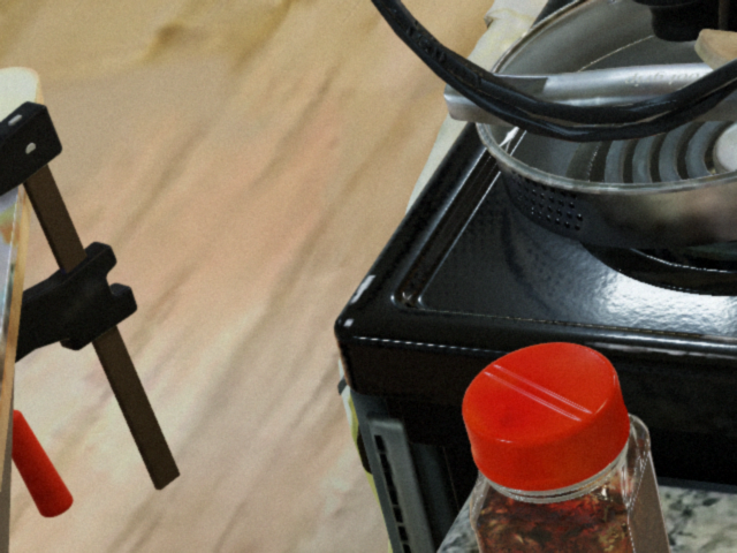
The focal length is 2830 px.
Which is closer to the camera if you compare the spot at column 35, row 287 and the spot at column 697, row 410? spot at column 697, row 410
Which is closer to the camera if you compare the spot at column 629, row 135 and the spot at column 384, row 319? spot at column 629, row 135
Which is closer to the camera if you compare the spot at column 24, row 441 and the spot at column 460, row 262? spot at column 460, row 262
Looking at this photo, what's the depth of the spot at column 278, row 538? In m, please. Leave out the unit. 2.51
